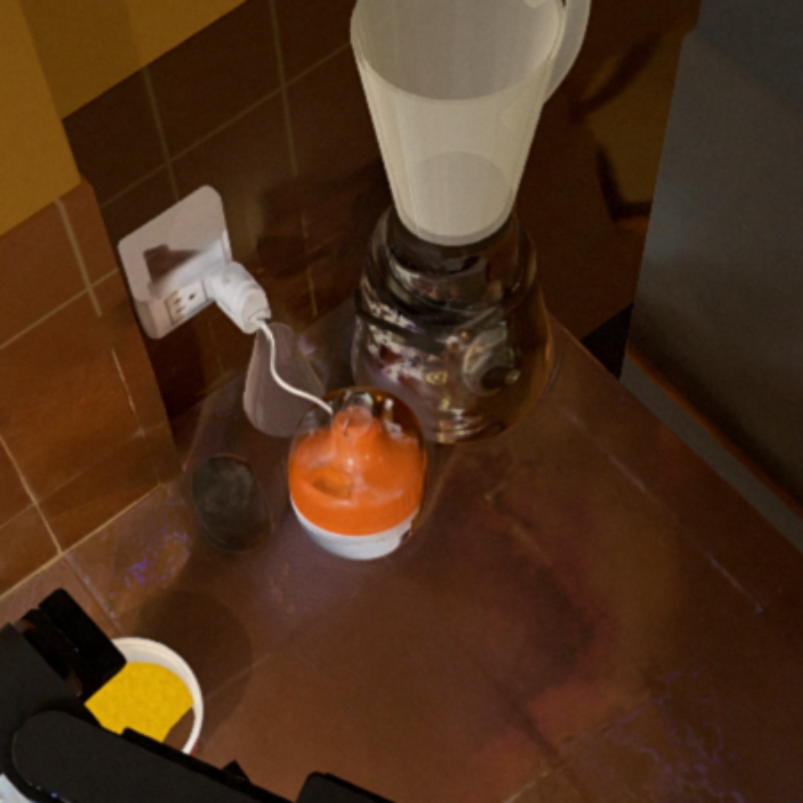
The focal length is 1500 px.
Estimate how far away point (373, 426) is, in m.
1.117
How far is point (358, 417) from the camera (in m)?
1.103
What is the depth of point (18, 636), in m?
0.837
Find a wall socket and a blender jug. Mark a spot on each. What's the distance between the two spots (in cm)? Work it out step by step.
Wall socket: at (187, 230), depth ≈ 109.2 cm
Blender jug: at (476, 22), depth ≈ 100.6 cm
Gap in the image plane ≈ 23.1 cm
Depth gap = 109.2 − 100.6 = 8.6 cm
Straight-line distance = √(gap in the image plane² + depth gap²) = √(23.1² + 8.6²) = 24.6 cm
